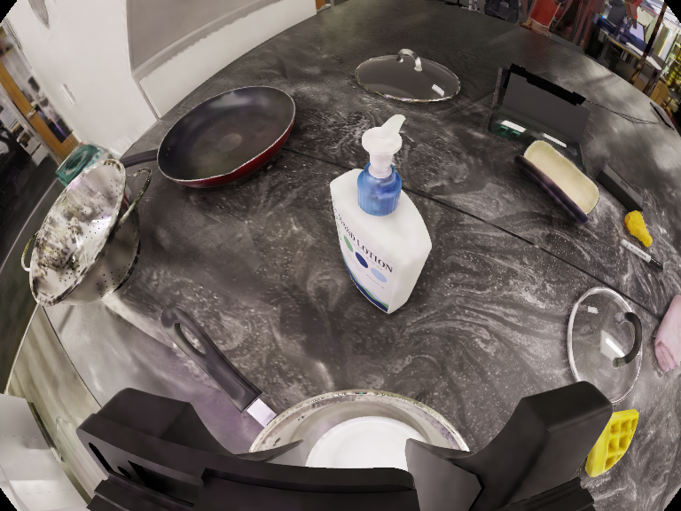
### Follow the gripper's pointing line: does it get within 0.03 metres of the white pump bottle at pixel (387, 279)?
no

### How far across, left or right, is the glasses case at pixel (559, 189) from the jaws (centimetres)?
30 right

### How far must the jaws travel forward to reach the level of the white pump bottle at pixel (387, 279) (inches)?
5

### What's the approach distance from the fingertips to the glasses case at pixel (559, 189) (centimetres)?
24

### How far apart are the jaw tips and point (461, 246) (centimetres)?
29

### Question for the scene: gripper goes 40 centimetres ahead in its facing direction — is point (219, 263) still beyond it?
no

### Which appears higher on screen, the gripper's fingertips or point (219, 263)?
point (219, 263)

